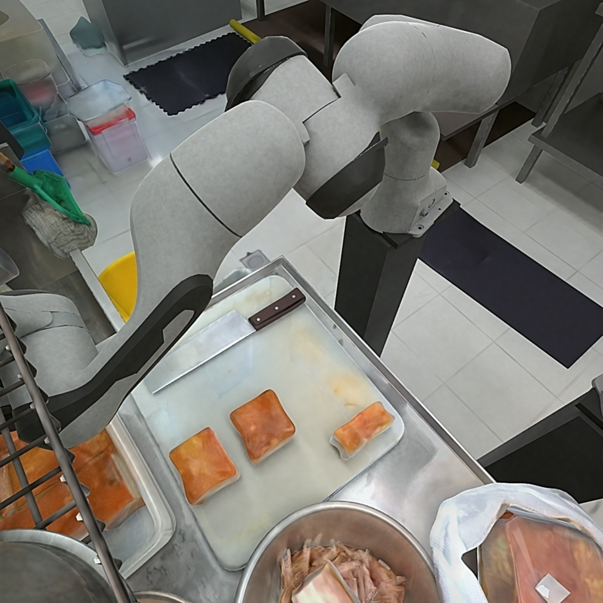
The range from the camera to the mop at (48, 227) is 1.11 m.
Weighing the white plastic bag at (462, 519) against the steel cleaver at (207, 341) for camera distance, the nearer is the white plastic bag.
From where the picture was taken, the orange pork block at (275, 428) is about 0.62 m away.
Of the surface at (438, 265) and the surface at (330, 428), the more remote from the camera is the surface at (438, 265).
From where the picture was taken, the surface at (250, 253) is about 1.98 m away.
